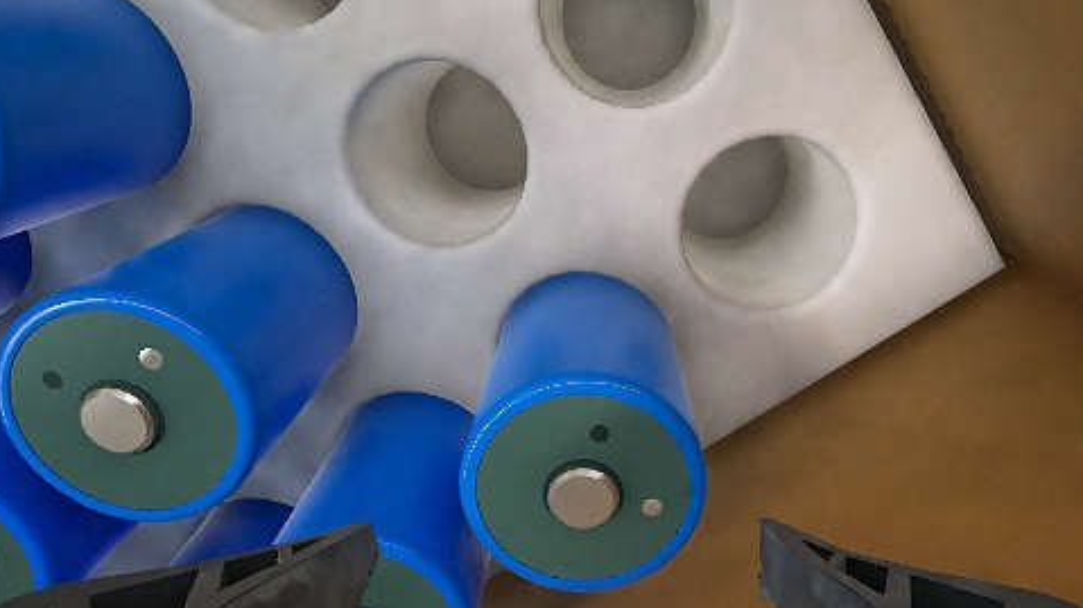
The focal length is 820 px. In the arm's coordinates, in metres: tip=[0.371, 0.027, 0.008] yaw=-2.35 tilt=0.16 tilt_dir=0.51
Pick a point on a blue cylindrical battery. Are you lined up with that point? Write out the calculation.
Blue cylindrical battery: pixel (568, 374)
Going straight down, the gripper lands at: (599, 522)
Gap right in the image ~ -0.004 m
Gap up in the image ~ 0.024 m
Image right, in the arm's axes = (cos(yaw), sin(yaw)) = (cos(-2.35), sin(-2.35)) = (-0.703, -0.711)
Image up, in the arm's axes = (-sin(yaw), cos(yaw)) = (0.711, -0.703)
Move = gap right * image right + gap up * image up = -0.004 * (-0.703, -0.711) + 0.024 * (0.711, -0.703) = (0.020, -0.014) m
New position = tip + move = (0.371, 0.027) + (0.020, -0.014) = (0.391, 0.013) m
Distance to move = sqrt(0.020**2 + (-0.014)**2) = 0.024 m
Lined up (within 0.02 m)? 0.024 >= 0.02, so no
